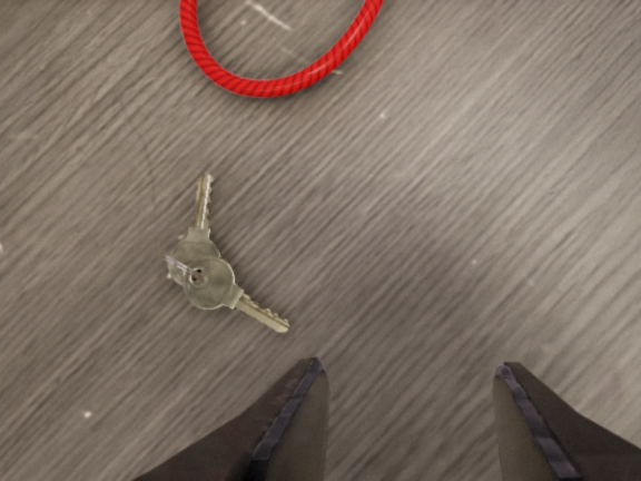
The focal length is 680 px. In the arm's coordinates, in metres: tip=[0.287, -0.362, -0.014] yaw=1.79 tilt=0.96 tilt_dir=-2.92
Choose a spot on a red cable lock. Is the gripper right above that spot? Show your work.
Red cable lock: at (372, 12)
Going straight down, the gripper lands at: (409, 351)
Error right in the picture ~ -0.008 m
Error up in the picture ~ 0.100 m
Picture right, in the arm's axes = (cos(yaw), sin(yaw)) = (cos(1.79), sin(1.79)) = (-0.217, 0.976)
Picture up, in the arm's axes = (-sin(yaw), cos(yaw)) = (-0.976, -0.217)
Move = error right * picture right + error up * picture up = -0.008 * (-0.217, 0.976) + 0.100 * (-0.976, -0.217) = (-0.096, -0.030) m
Target = tip + move = (0.287, -0.362) + (-0.096, -0.030) = (0.191, -0.392) m
Length of the move = sqrt((-0.096)**2 + (-0.030)**2) = 0.101 m
Lined up (within 0.02 m)? 0.101 >= 0.02, so no
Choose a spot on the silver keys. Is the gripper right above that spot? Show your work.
Silver keys: at (217, 278)
Going straight down, the gripper lands at: (409, 351)
Error right in the picture ~ -0.055 m
Error up in the picture ~ 0.021 m
Picture right, in the arm's axes = (cos(yaw), sin(yaw)) = (cos(1.79), sin(1.79)) = (-0.217, 0.976)
Picture up, in the arm's axes = (-sin(yaw), cos(yaw)) = (-0.976, -0.217)
Move = error right * picture right + error up * picture up = -0.055 * (-0.217, 0.976) + 0.021 * (-0.976, -0.217) = (-0.009, -0.058) m
Target = tip + move = (0.287, -0.362) + (-0.009, -0.058) = (0.278, -0.420) m
Length of the move = sqrt((-0.009)**2 + (-0.058)**2) = 0.059 m
Lined up (within 0.02 m)? 0.059 >= 0.02, so no
